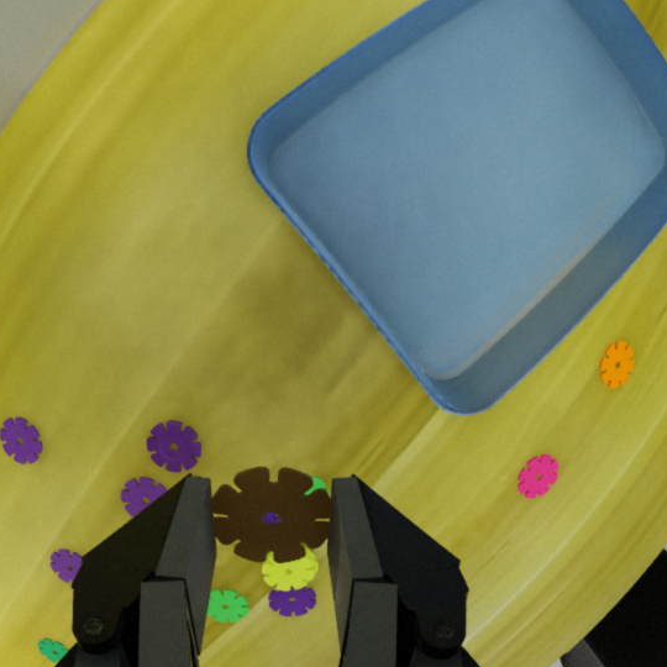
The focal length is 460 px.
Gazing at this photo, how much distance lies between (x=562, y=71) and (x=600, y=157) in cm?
6.1

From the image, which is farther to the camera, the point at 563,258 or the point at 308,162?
the point at 563,258

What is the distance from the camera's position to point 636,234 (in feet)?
0.771

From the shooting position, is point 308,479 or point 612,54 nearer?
point 308,479

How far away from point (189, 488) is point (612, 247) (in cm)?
26.5

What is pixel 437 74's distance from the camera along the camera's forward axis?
9.04 inches

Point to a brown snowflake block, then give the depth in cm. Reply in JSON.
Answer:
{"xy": [287, 537], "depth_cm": 11.4}

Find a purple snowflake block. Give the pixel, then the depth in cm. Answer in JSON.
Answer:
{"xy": [16, 430], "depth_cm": 23.3}

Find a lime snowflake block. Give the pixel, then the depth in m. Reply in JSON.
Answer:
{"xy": [302, 572], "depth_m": 0.260}

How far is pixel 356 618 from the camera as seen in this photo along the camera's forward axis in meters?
0.069

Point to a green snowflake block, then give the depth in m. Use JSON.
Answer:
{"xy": [232, 609], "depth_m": 0.270}

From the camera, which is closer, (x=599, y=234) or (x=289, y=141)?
(x=289, y=141)

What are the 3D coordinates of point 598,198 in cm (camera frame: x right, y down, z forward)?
(17.2, -8.3, 25.4)

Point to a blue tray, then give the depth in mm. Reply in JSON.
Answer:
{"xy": [415, 152], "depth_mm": 236}

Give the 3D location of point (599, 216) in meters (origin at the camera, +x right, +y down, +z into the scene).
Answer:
(0.173, -0.072, 0.256)

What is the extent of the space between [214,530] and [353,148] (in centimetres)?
19.7

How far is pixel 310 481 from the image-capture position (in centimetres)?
11.0

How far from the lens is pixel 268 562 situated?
25.9 cm

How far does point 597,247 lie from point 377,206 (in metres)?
0.145

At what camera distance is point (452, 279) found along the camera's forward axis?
249mm

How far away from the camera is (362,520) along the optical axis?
0.096m

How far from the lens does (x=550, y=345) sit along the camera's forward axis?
226mm
